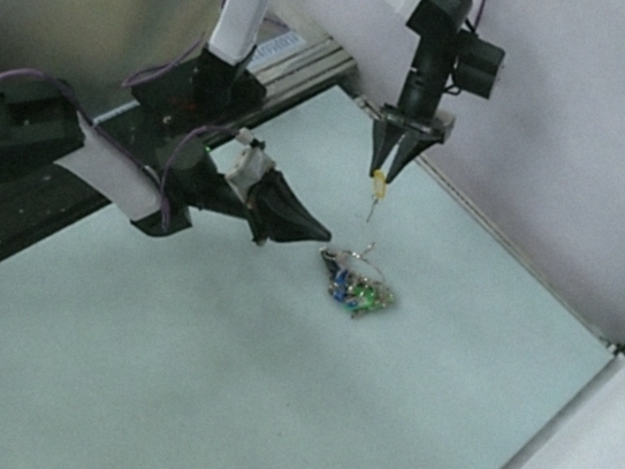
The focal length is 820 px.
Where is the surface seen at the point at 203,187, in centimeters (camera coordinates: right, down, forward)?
(-14.6, -6.3, 114.0)

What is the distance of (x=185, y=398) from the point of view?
116.2cm

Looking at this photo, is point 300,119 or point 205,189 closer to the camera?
point 205,189

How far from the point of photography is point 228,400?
1169 millimetres

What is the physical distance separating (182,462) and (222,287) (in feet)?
0.92

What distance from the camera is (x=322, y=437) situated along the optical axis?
115.8cm

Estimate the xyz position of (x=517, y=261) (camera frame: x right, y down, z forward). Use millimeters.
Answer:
(353, 45, 1390)

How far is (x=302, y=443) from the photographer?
3.768ft

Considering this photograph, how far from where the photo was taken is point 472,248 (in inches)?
54.73

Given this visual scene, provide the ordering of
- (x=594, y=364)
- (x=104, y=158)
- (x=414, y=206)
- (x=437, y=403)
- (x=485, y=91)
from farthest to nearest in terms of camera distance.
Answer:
(x=414, y=206), (x=594, y=364), (x=437, y=403), (x=485, y=91), (x=104, y=158)

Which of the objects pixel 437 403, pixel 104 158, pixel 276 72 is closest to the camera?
pixel 104 158

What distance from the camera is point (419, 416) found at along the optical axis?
1.20 m

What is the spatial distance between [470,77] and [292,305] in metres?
0.43

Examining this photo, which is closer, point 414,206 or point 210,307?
point 210,307

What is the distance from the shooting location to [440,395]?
1.22 meters

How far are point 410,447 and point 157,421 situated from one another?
14.10 inches

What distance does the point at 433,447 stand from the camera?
3.848 ft

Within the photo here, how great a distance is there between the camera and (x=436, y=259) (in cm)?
136.4

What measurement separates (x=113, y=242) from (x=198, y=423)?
0.32 metres

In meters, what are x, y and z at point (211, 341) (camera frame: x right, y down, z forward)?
(-0.147, 0.157, 1.217)

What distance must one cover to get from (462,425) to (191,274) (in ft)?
1.54

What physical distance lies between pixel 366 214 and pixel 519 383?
0.38 meters
